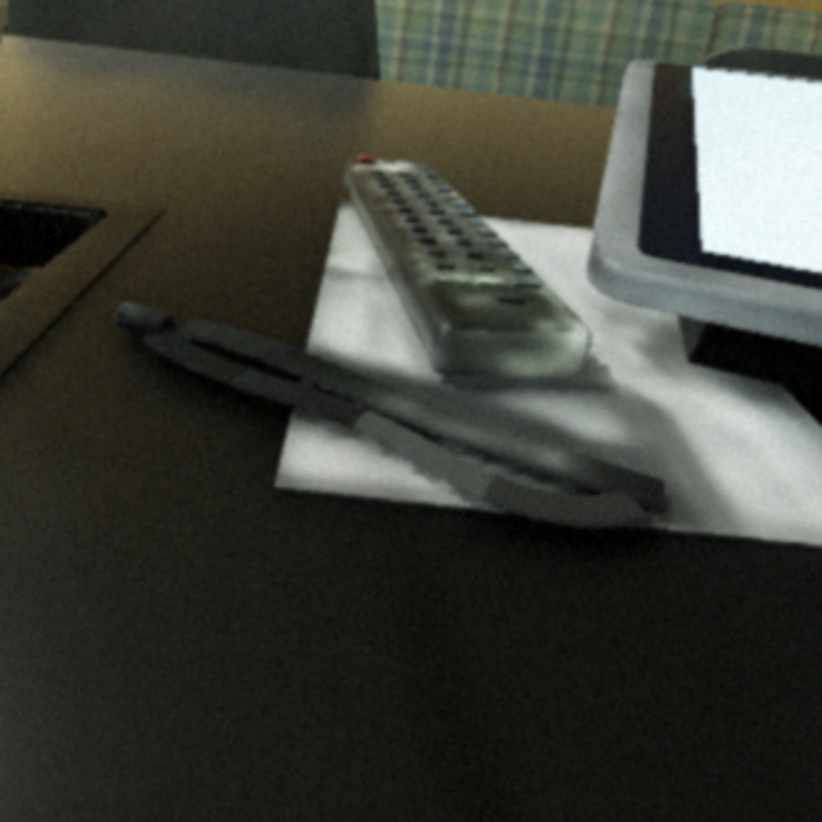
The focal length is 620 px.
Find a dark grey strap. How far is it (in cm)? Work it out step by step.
Location: (338, 408)
Opposite edges: (117, 324), (626, 527)
Span in the image = sqrt((626 - 117)^2 + (527 - 324)^2) = 548 px
Physical span ≈ 13.6 cm
Depth = focal length * physical span / span in the image = 620 * 13.6 / 548 = 15.4 cm
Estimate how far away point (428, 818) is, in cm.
8.1
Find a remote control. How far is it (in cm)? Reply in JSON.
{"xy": [510, 313], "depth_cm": 16.8}
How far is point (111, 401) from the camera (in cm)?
15.0
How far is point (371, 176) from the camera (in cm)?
27.6
